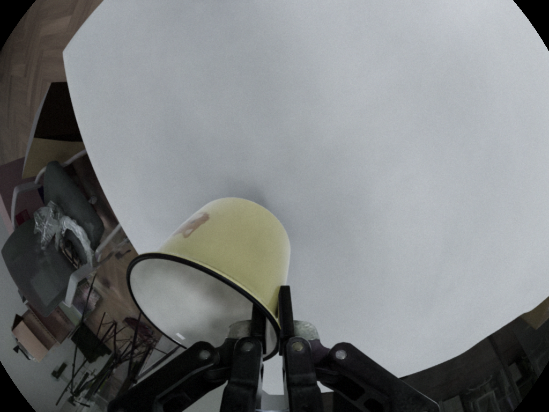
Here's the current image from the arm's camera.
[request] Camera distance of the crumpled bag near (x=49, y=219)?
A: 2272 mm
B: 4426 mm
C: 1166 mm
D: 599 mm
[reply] D
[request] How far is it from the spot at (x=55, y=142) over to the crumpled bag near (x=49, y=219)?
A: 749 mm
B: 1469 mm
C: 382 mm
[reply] C
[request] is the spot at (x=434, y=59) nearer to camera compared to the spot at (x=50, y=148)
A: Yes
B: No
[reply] A
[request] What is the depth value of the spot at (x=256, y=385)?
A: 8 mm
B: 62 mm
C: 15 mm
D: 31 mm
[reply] B
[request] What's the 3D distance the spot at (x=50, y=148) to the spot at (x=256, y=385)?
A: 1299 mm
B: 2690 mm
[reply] A
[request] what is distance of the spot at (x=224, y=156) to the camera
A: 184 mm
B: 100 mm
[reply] A
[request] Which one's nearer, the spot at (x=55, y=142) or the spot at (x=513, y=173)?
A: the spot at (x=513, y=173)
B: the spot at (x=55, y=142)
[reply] A
